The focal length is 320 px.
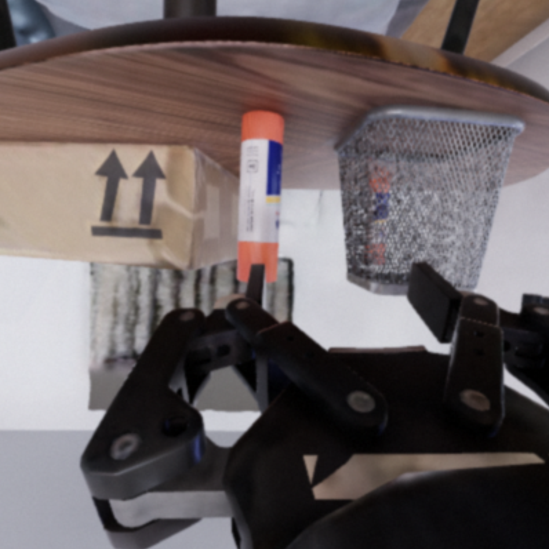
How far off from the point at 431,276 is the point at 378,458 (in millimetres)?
97

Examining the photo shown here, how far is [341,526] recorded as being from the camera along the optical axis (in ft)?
0.134

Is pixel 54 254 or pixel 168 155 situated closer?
pixel 168 155

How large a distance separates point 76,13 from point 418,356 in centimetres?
94.8

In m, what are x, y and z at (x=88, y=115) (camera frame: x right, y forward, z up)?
(-0.124, 0.217, 0.108)

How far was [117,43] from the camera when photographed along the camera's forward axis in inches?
5.27

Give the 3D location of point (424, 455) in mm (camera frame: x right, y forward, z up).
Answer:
(31, 67, -37)

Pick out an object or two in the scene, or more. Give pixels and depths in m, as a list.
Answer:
- glue stick [254, 162]: 0.194 m
- brown cardboard box [191, 226]: 0.286 m
- grey mesh basket [404, 112]: 0.169 m

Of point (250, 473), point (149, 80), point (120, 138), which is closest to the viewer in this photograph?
point (250, 473)

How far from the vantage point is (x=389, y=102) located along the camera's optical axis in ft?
0.556

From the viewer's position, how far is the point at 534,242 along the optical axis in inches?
60.60

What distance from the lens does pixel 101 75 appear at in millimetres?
158

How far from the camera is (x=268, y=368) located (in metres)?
0.097

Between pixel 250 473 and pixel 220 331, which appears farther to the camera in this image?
pixel 220 331

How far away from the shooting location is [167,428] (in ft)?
0.248

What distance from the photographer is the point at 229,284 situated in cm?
210.9

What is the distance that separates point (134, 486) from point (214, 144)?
25.7 centimetres

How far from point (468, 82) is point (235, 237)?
318 millimetres
